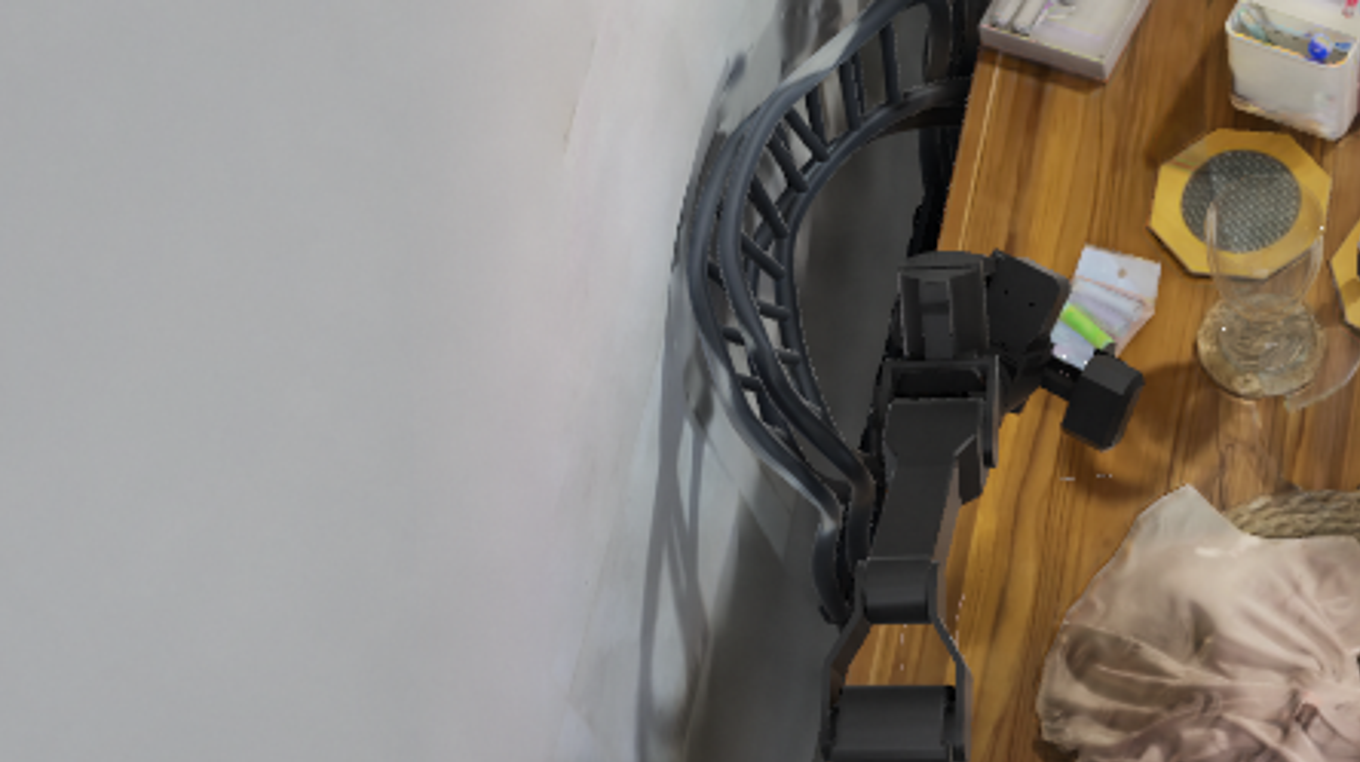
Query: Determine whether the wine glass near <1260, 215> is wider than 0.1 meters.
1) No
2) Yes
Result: 1
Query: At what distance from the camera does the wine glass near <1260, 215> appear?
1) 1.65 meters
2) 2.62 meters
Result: 1
